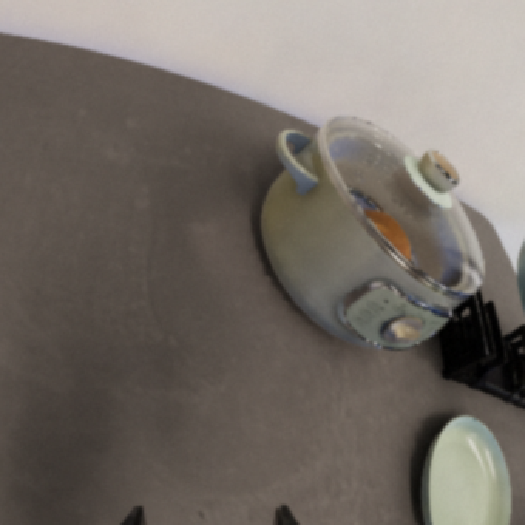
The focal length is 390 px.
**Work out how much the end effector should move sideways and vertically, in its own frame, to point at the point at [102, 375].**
In the end effector's frame, pointing the fingers straight at the point at [102, 375] calls for a shift of 8.7 cm left and 7.1 cm down.

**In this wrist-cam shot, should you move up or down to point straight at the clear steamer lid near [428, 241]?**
In the picture, up.

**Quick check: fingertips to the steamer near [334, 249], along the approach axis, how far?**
Close to 24.1 cm.

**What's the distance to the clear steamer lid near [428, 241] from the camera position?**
I'd estimate 29.8 cm.

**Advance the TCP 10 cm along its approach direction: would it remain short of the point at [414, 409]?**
Yes

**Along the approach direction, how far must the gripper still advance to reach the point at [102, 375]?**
16.7 cm ahead.

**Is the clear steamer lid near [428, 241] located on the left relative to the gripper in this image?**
No

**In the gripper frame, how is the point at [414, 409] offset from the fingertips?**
It's 23.2 cm right, 18.9 cm down and 24.6 cm forward.

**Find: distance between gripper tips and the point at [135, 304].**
Roughly 24.1 cm.

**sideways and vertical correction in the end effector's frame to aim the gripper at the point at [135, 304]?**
The alignment correction needed for the point at [135, 304] in the tool frame is 7.0 cm left and 3.9 cm down.

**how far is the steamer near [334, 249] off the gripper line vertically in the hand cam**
Shift 0.7 cm up to line up.

